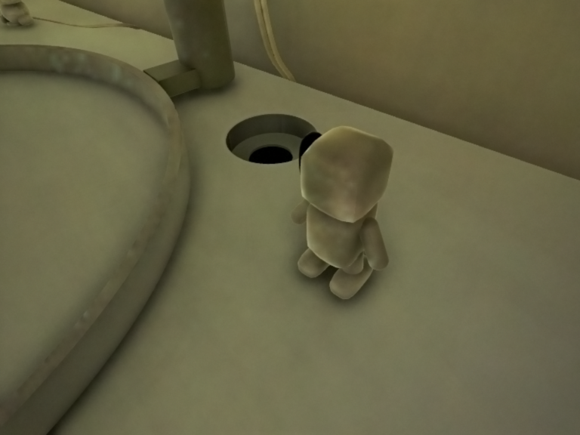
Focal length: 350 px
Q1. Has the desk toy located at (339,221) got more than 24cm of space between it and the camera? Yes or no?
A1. no

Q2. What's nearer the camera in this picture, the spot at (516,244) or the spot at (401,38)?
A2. the spot at (516,244)

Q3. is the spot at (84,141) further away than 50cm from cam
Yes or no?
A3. no

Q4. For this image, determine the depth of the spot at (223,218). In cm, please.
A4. 19.2cm

